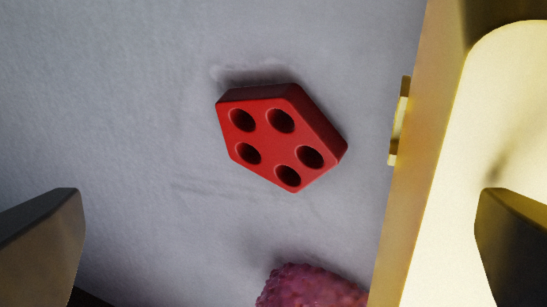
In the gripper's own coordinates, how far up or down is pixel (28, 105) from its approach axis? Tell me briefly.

It's 4.0 inches down in the gripper's frame.

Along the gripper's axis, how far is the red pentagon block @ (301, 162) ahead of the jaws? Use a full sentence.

The fingertips would come level with the red pentagon block after a forward move of 5.1 inches.

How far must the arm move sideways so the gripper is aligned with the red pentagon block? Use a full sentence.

Compared with the fingertips, the red pentagon block sits off to the side by 0.5 inches right.

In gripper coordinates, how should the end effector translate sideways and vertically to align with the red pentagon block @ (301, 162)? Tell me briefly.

You'd move 0.5 inches right and 2.9 inches down.

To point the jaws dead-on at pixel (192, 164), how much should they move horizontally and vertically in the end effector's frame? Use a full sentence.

It's 1.5 inches left and 4.2 inches down in the gripper's frame.

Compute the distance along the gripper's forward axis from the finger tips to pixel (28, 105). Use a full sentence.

The forward offset of pixel (28, 105) from the gripper's fingertips along the gripper's pointing direction is 9.3 inches.

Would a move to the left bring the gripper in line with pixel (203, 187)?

yes

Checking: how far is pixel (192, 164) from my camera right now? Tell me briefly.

In camera coordinates, pixel (192, 164) has a depth of 13.3 inches.

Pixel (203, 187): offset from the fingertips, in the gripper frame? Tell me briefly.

Move 1.3 inches left, 4.8 inches down and 7.3 inches forward.

